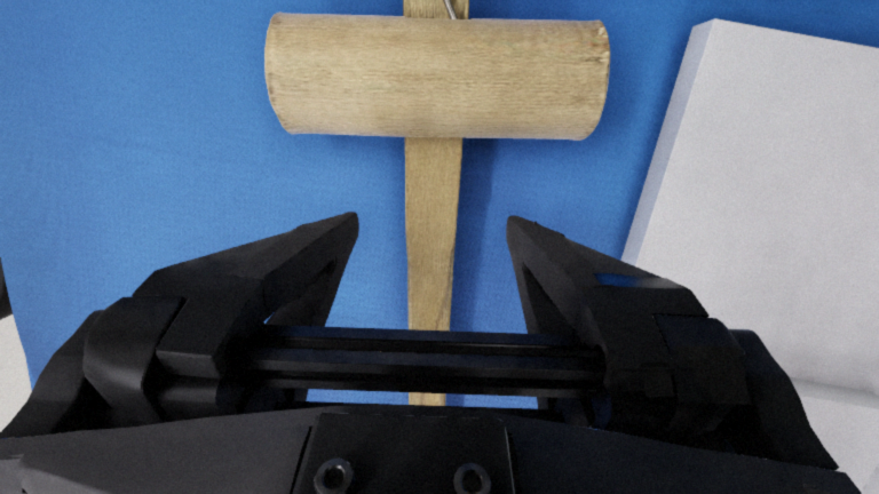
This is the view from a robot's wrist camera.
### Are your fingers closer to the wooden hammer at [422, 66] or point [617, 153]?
wooden hammer

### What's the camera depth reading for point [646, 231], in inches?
7.4

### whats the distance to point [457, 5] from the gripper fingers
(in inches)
3.0

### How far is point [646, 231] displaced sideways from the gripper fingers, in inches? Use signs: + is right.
3.8

